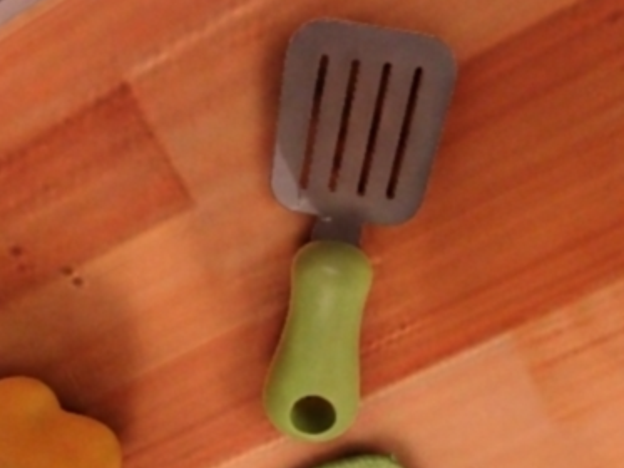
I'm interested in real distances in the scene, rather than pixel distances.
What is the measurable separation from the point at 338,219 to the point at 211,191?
0.093 ft

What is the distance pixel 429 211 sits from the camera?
143 millimetres

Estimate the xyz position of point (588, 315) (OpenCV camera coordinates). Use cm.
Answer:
(6.4, 2.0, 15.0)

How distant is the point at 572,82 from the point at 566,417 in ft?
0.257

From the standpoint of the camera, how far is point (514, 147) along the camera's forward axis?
0.141m

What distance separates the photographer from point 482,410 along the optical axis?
0.154 metres

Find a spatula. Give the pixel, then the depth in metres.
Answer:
(335, 321), 0.130 metres

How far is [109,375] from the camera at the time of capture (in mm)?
149

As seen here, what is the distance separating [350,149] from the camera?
0.442 ft

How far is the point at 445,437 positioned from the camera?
0.511ft

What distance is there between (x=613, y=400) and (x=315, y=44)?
0.110 metres

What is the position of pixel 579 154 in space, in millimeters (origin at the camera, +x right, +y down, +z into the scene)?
(57, -16, 142)

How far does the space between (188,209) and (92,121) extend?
27 millimetres

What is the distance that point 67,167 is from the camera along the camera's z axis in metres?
0.138

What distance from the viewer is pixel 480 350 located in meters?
0.151
